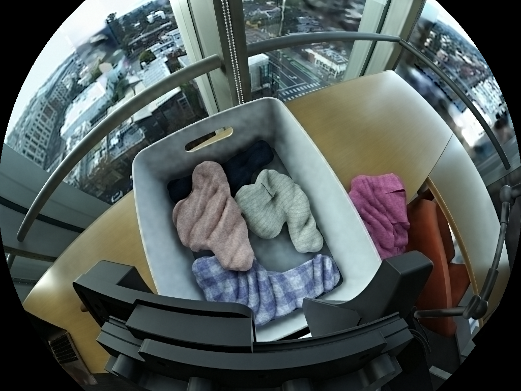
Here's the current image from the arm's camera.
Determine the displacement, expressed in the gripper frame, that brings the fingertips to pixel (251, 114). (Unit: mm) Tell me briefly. It's 11 mm left, 191 mm up and 237 mm forward.
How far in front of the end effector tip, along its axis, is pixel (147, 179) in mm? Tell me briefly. 192 mm more.
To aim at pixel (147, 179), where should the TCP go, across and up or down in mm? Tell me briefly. The offset is 209 mm left and 79 mm up.
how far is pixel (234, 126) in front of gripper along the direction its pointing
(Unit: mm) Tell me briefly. 243 mm ahead.
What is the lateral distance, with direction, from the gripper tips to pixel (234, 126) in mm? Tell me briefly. Should be 43 mm left.
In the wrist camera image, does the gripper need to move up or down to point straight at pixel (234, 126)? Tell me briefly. I'd say up.
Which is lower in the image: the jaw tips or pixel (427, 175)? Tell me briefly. In the image, the jaw tips appear lower than pixel (427, 175).
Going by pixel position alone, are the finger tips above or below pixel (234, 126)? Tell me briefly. The finger tips appear below pixel (234, 126) in the camera image.
